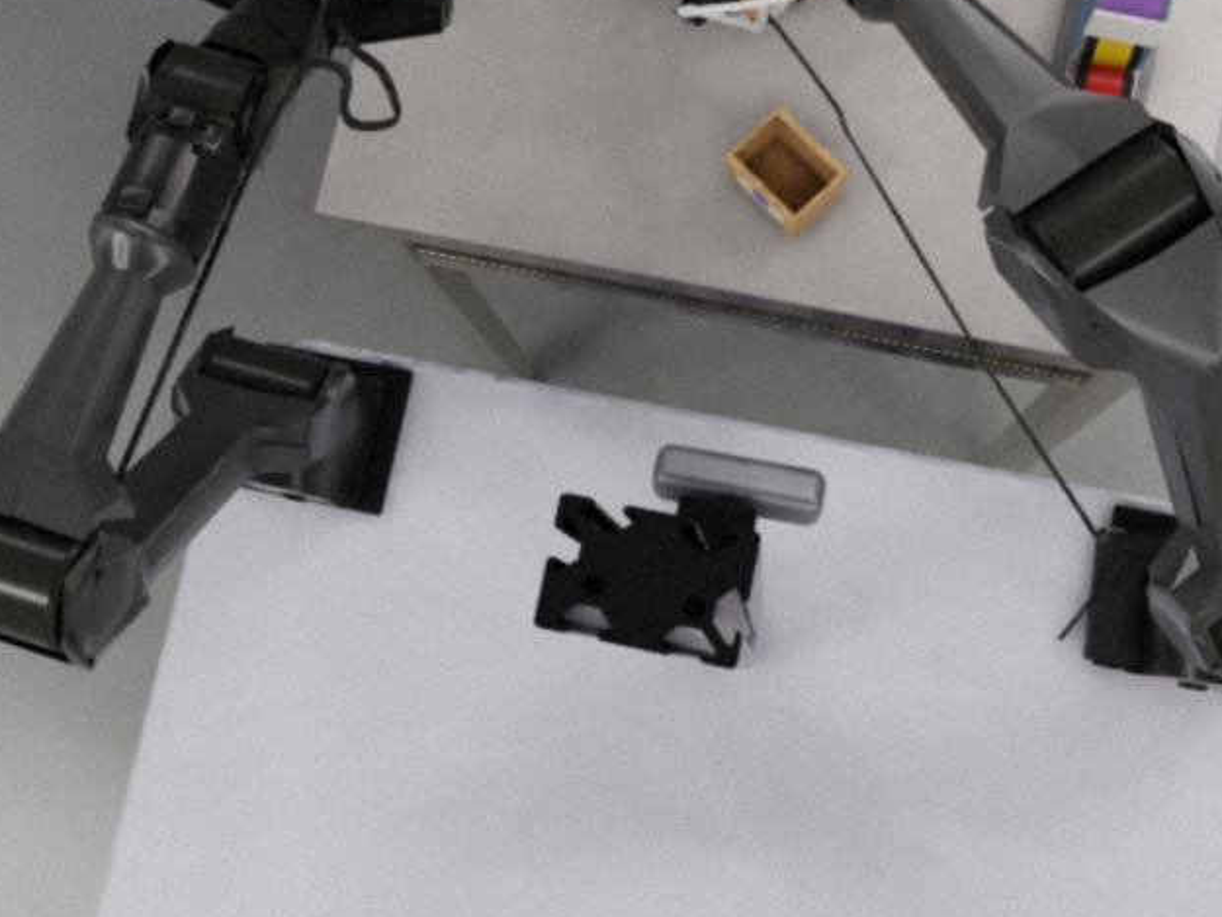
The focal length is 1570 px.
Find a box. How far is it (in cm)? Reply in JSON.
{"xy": [783, 147], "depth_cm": 108.0}
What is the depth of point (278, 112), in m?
0.792
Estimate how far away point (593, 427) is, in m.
1.106
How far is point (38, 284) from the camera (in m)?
2.005
